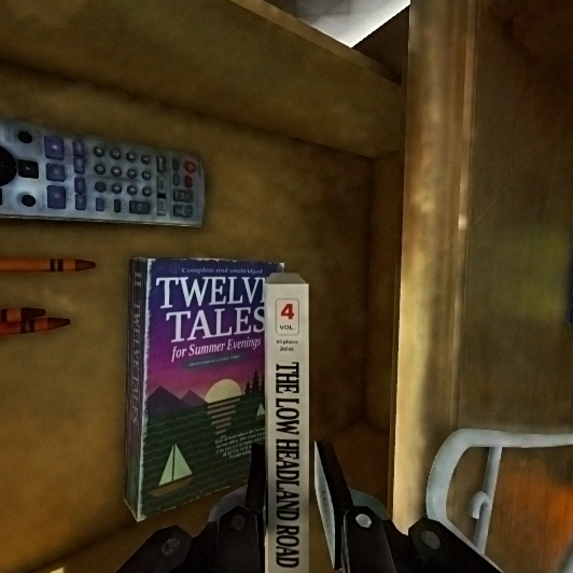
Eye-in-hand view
[request] Can you tell how far the white plastic hanger at (x=484, y=498) is from the camera? Report lengths in cm. Leave out the unit.
[reply] 15.1
[request] Identify the one closer to the camera: the orange crayon at (x=19, y=316) or the white paperback book at (x=284, y=338).
[reply] white paperback book
[request] Need depth of the spot at pixel (x=266, y=246) from the camera. Report lengths in cm. Leave out the unit.
[reply] 26.0
[request] Check whether the distance from the camera to the spot at pixel (x=181, y=554) exceeds 20 centimeters. True or false?
[reply] false
[request] how far apart the white paperback book at (x=284, y=338) and the white plastic hanger at (x=484, y=498)
Report lengths in cm. Leave out the unit.
[reply] 12.8
[request] What is the distance between the camera and the spot at pixel (x=522, y=58)? Report lengths in cm. Leave out the unit.
[reply] 14.7
